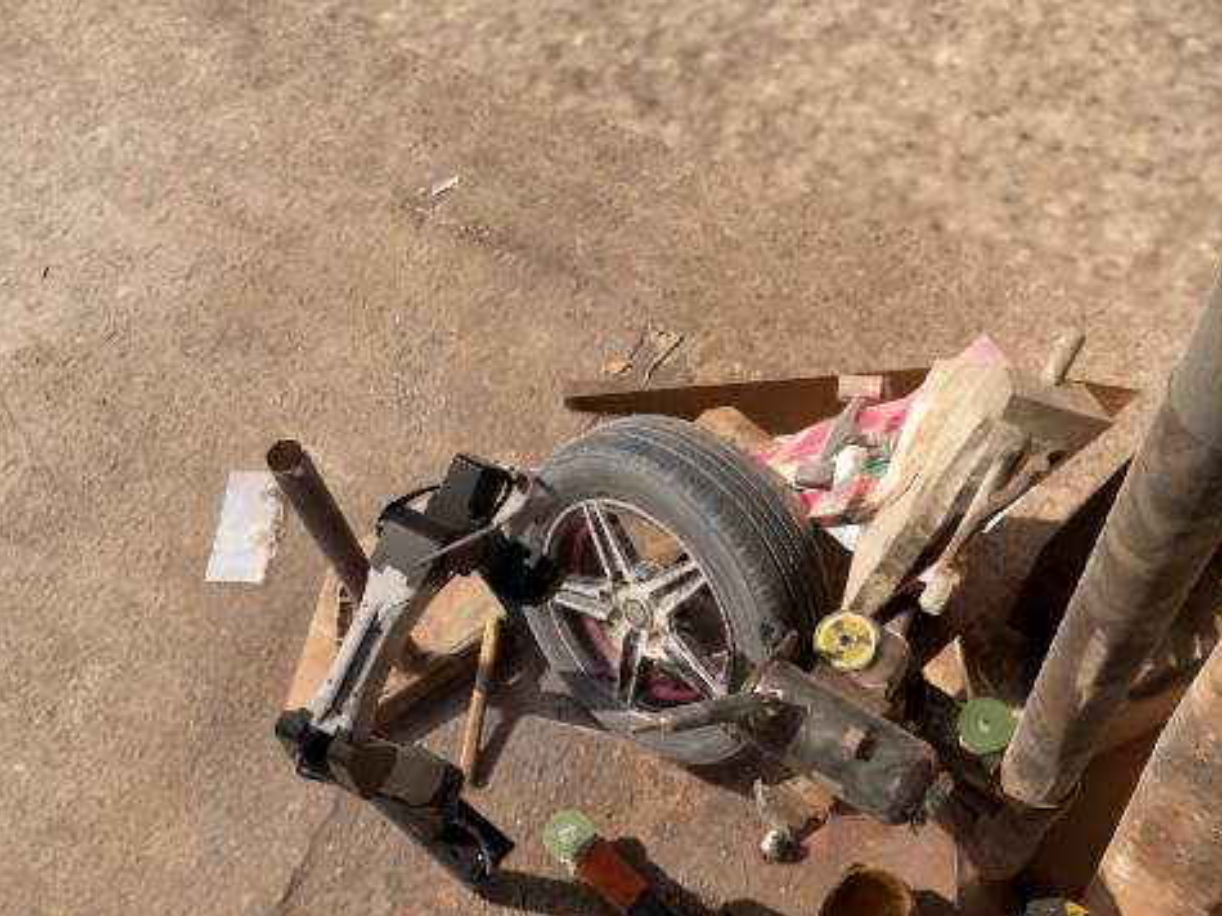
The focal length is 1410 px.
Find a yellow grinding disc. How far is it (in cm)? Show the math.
Position in the image: (855, 657)
Edge pixels: (813, 640), (879, 640)
Apparent size = 879 - 813 = 66 px
Actual size: about 8.3 cm
Depth = focal length * actual size / apparent size = 1410 * 8.3 / 66 = 177.3 cm
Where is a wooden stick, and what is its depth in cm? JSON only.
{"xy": [472, 750], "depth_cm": 225.2}
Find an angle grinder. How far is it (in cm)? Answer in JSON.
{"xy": [577, 852], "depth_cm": 212.0}
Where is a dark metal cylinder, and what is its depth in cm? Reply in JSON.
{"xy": [806, 737], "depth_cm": 163.5}
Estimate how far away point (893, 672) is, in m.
1.76
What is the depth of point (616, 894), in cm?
212.0
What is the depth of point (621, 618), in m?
2.12
